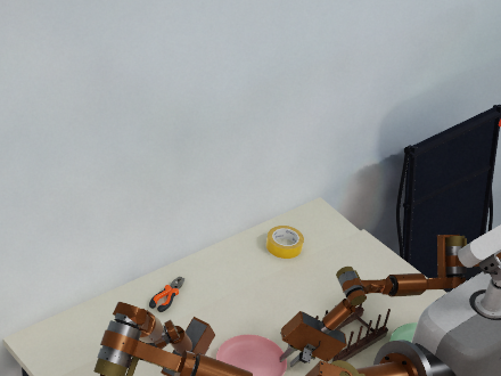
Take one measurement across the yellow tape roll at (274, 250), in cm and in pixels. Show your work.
True span ~ 11.6 cm
Opposite edges: (266, 242), (304, 242)
Span in pixels = 304 - 266 = 38 px
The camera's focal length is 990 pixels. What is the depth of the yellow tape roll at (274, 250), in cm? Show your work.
Depth = focal length * true span / span in pixels = 990 * 11.6 / 38 = 302.2 cm
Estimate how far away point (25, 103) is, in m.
2.271
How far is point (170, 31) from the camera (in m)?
2.414
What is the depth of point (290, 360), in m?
2.751
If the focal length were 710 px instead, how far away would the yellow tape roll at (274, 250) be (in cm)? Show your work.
Depth = focal length * true span / span in pixels = 710 * 11.6 / 38 = 216.7 cm
